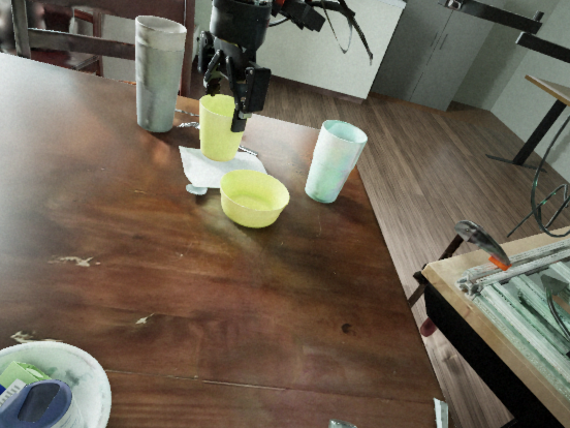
depth of the yellow cup at (211, 125)
Round it.
=> approximately 0.58 m
What is the distance between the camera and the pale teal cup at (341, 155)? Round it.
=> approximately 0.70 m
What distance is the tall grey cup at (160, 113) from the camera at? Round it.
=> approximately 0.79 m
